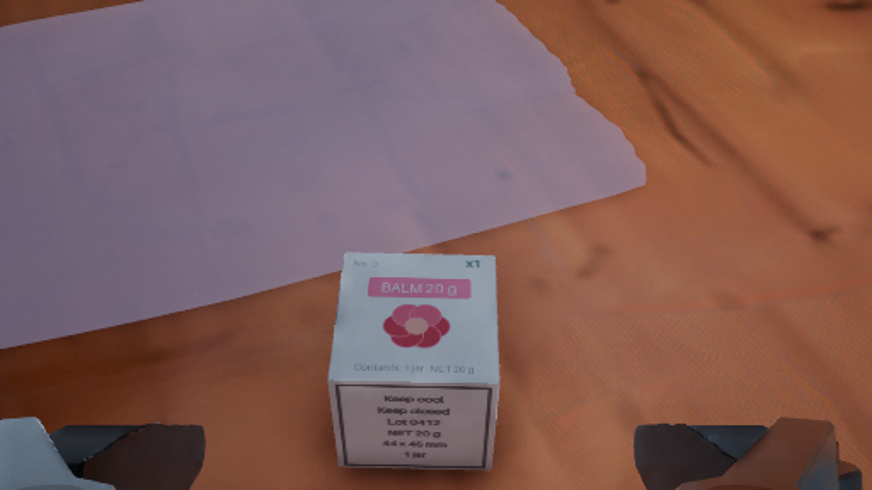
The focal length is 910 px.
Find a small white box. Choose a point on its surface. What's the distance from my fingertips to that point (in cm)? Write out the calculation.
Where the fingertips would meet: pixel (420, 438), depth ≈ 17.8 cm
Small white box: pixel (385, 351), depth ≈ 23.3 cm
Ahead = object depth - fingertip depth = 23.3 - 17.8 = 5.5 cm
Right of the fingertips ≈ -1.0 cm
Down from the fingertips ≈ -1.1 cm
Straight-line distance = sqrt(ahead^2 + right^2 + down^2) = sqrt(5.5^2 + (-1.0)^2 + (-1.1)^2) = 5.7 cm
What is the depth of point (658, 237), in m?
0.322
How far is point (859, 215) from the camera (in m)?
0.331
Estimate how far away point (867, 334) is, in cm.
29.1
